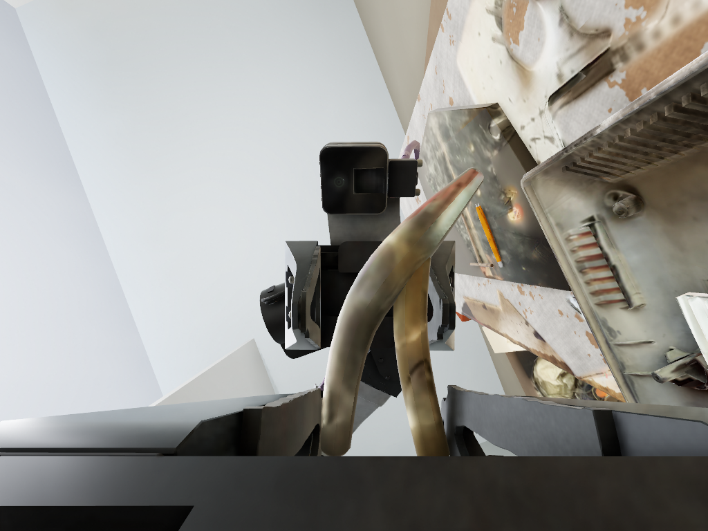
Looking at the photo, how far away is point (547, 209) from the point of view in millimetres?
267

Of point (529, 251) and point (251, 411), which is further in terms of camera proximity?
point (529, 251)

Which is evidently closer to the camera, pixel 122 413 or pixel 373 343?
pixel 122 413

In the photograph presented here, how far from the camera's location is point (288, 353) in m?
0.300

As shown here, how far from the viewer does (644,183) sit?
0.691 feet

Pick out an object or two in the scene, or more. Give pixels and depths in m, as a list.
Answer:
- orange tweezers (493, 246): 0.459 m
- olive-brown pliers (402, 278): 0.085 m

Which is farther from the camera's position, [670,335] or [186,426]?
[670,335]

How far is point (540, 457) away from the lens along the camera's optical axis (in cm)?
2.5

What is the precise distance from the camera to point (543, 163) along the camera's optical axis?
24.0 centimetres

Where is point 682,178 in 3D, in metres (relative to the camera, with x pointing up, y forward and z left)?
(0.053, 0.187, -0.200)

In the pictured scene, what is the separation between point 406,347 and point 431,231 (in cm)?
3.3

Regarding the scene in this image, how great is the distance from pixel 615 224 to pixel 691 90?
12.1cm

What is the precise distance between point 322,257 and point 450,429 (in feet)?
0.456

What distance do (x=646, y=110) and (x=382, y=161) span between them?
137 mm

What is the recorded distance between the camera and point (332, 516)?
0.76 inches

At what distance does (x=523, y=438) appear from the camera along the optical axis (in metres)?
0.054

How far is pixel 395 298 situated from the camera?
8.8 centimetres

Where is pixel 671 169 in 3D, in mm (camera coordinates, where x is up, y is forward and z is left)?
(60, 191, -197)
